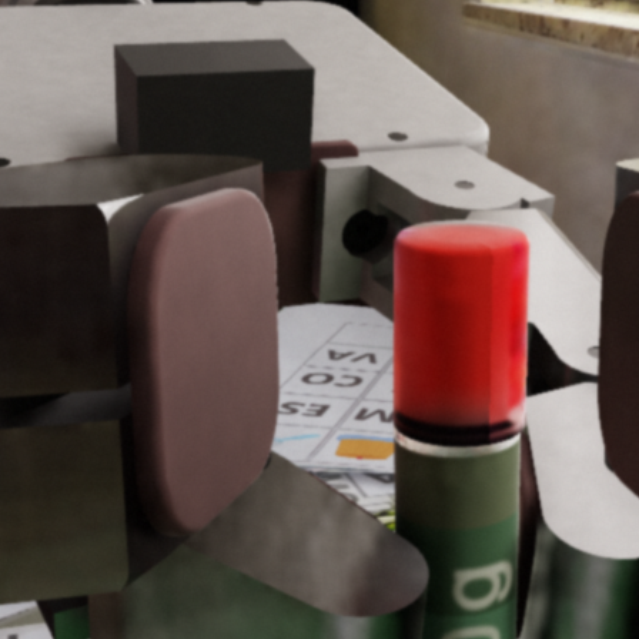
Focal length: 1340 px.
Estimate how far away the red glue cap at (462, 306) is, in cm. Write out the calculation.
Real size ≈ 3.3 cm
Edge pixels: (462, 221), (462, 447)
Size in the image = 447 - 221 = 226 px
Distance from the camera = focal length * real size / size in the image = 1340 * 3.3 / 226 = 19.6 cm
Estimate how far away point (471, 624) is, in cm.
20.5
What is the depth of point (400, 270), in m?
0.190
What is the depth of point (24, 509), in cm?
11.0
